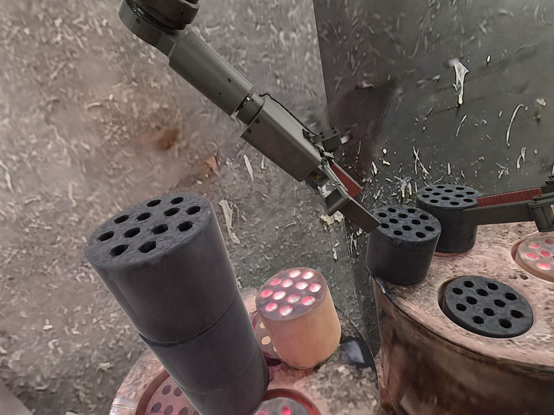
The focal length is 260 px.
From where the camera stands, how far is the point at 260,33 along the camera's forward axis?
1.591 feet

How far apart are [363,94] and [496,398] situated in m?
0.55

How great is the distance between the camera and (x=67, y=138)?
0.46m

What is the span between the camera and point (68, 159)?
0.47 meters

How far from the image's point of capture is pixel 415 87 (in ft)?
1.90

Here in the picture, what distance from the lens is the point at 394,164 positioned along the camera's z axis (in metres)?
0.64

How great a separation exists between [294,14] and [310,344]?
0.55 metres

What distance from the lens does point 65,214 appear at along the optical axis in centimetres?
49.9

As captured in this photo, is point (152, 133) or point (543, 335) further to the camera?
point (152, 133)

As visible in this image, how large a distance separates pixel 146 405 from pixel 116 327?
11.23 inches

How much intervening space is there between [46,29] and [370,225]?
1.886 feet

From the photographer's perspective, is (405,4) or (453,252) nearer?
(453,252)

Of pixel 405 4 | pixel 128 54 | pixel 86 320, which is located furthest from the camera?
pixel 86 320

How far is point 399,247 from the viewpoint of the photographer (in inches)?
15.28

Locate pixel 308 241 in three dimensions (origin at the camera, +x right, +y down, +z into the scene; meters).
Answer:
(0.078, 0.082, 0.650)

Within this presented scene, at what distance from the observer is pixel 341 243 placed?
0.68 m

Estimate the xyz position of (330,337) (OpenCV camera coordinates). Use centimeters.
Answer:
(6.9, 16.8, 34.0)
